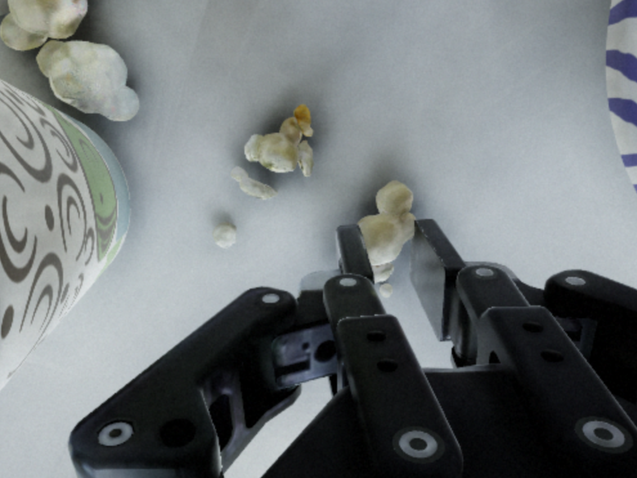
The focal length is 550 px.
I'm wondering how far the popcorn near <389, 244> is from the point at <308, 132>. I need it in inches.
Looks like 1.6 in.
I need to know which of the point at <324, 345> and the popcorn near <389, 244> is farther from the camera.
The more distant is the popcorn near <389, 244>.
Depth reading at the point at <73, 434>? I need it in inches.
Around 3.3 in.
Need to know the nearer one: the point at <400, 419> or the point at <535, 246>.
The point at <400, 419> is in front.
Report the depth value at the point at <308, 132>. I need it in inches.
Roughly 6.3 in.
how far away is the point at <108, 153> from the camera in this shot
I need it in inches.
About 6.4 in.
